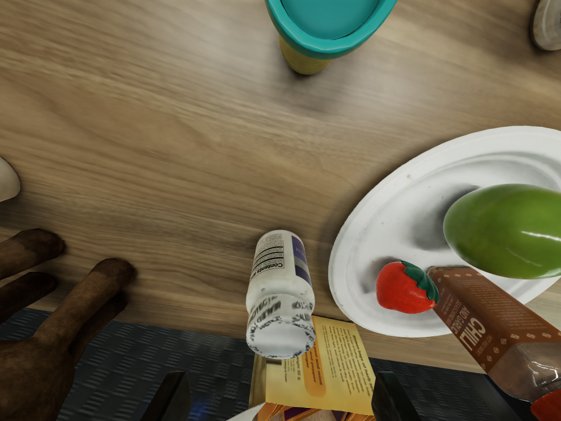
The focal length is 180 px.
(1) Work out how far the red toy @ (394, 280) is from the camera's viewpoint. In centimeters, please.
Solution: 15 cm.
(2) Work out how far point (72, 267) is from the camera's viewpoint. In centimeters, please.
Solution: 18 cm.
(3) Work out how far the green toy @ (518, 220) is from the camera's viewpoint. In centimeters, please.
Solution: 10 cm.
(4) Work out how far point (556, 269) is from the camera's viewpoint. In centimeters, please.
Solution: 10 cm.
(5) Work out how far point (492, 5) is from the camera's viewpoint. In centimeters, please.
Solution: 10 cm.
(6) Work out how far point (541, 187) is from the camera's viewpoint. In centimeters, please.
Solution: 11 cm.
